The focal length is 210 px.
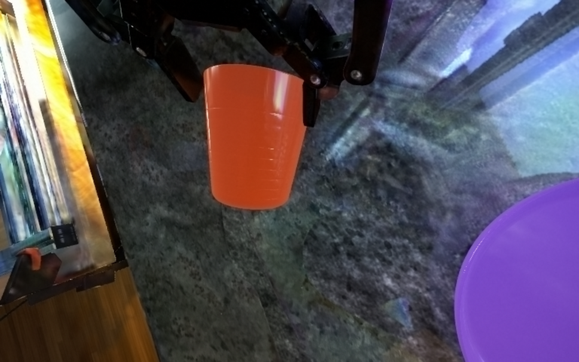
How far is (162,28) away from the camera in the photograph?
0.109 metres

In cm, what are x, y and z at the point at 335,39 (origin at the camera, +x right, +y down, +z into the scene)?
(2.1, -6.5, 9.6)

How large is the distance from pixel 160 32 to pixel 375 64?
111 mm

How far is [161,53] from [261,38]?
79 mm

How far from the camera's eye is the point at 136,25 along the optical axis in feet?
0.312

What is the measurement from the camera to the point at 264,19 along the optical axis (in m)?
0.075

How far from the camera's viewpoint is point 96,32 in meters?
0.113

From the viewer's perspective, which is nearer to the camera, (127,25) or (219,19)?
(219,19)

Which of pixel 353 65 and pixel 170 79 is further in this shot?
pixel 170 79

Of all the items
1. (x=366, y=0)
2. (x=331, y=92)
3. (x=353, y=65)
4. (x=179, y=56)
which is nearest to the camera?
(x=366, y=0)

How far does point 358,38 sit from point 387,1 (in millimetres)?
14

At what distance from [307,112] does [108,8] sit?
126mm

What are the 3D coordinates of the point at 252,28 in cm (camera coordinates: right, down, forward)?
(-1.4, -5.8, 7.9)

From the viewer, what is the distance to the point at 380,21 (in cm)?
6.8

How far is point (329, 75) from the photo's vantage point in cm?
9.8

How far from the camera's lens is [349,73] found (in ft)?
0.296

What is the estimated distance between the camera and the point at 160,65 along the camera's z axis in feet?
0.422
